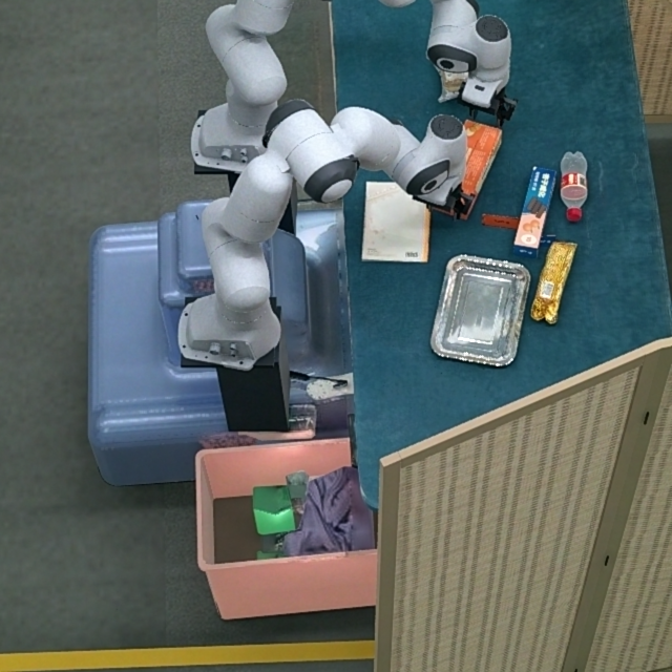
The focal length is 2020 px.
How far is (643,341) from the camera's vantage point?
14.357ft

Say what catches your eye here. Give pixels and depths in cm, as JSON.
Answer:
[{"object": "clear plastic bottle", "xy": [569, 172], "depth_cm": 452.5}, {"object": "tray", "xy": [477, 302], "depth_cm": 443.7}, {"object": "golden snack package", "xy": [548, 277], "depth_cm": 440.4}]

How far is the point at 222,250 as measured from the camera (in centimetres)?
407.7

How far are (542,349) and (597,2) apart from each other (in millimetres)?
950

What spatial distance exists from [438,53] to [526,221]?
1.404 feet

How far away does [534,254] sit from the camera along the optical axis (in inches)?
175.95

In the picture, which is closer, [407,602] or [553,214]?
[407,602]

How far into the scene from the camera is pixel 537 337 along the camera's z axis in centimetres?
439.1

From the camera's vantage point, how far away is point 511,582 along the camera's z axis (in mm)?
3924

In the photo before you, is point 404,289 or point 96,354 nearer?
point 404,289

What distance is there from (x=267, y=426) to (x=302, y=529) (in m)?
0.266

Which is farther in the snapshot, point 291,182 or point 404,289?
point 404,289

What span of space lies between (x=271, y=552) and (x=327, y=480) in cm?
21.9

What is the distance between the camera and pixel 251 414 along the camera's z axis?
4.620 m

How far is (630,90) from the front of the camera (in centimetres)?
469.1

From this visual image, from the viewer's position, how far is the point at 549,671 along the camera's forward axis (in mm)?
4529

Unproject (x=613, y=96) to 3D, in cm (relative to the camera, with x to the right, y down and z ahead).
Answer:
(64.5, -55.7, 468.6)

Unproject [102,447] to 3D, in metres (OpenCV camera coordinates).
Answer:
(-0.548, 0.262, 4.736)
